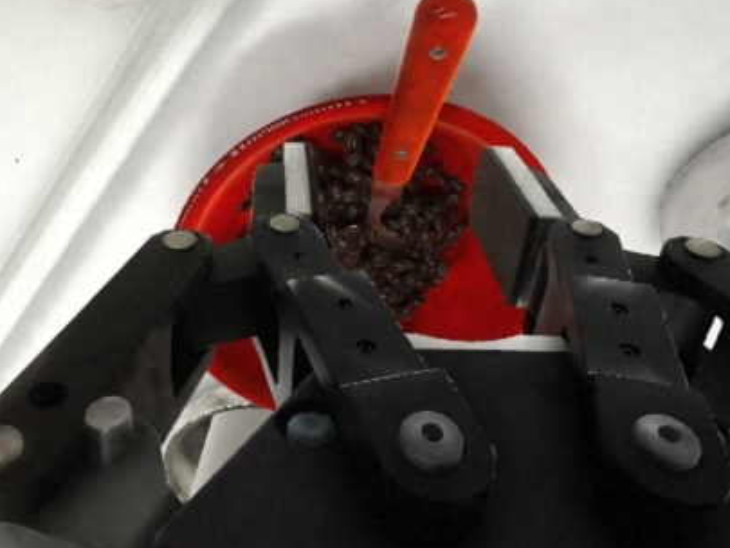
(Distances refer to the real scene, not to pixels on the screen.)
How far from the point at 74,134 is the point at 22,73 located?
0.032 metres

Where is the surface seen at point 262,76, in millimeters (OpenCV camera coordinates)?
(-44, -84, 281)

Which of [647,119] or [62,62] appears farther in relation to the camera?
[647,119]

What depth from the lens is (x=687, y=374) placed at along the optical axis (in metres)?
0.130

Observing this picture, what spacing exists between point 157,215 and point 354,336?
0.243m

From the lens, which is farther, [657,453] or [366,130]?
[366,130]

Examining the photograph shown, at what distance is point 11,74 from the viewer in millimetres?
259

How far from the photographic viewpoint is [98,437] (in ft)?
0.265

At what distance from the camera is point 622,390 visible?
0.085 meters

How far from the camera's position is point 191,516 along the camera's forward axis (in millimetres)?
73

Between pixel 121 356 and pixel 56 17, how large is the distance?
213 millimetres

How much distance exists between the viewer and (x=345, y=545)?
2.86 inches

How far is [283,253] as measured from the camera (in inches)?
4.53

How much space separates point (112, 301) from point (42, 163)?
0.217 metres

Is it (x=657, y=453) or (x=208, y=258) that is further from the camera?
(x=208, y=258)

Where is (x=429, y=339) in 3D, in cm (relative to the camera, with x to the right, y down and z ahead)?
(0.9, 0.9, 10.3)

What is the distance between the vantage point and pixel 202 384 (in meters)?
0.378
